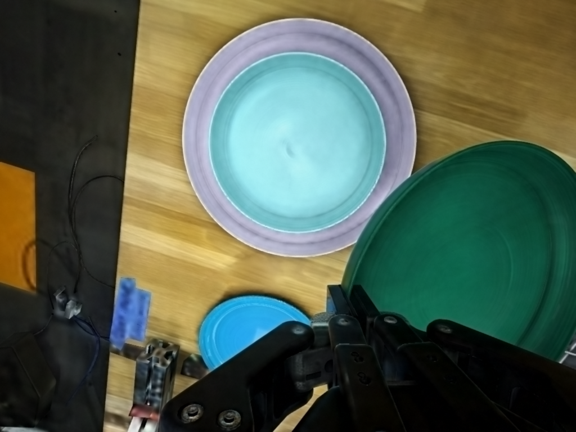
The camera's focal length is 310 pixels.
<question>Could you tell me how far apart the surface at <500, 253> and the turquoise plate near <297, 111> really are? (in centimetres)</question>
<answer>22.5 cm.</answer>
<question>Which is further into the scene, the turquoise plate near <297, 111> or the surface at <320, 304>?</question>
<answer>The surface at <320, 304>.</answer>
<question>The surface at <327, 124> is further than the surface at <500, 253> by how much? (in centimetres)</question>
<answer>12.4 cm.</answer>
